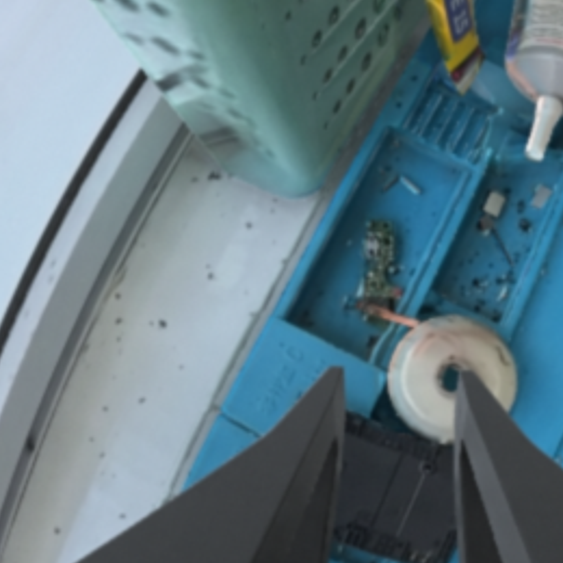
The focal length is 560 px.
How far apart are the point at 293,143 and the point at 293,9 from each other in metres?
0.055

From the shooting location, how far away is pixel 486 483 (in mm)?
75

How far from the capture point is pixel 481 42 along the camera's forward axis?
22.8 centimetres

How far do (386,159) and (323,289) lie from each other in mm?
61

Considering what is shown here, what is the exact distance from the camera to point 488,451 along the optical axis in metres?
0.074

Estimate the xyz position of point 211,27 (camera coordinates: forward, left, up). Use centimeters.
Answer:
(12.7, 1.9, 6.2)

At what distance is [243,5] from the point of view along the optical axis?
0.125m

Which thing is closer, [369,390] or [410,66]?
[369,390]

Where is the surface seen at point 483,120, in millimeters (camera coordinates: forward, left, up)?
(215, -83, 68)

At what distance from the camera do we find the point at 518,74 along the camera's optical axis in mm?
191

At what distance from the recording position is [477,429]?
83 mm

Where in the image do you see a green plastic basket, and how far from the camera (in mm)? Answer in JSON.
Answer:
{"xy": [310, 89], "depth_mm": 180}

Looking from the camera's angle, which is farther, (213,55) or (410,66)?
(410,66)

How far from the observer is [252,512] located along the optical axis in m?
0.063

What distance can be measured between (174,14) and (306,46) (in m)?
0.052

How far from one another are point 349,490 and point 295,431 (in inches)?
4.95

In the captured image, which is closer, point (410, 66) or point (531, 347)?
point (531, 347)

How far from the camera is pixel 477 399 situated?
0.304 ft
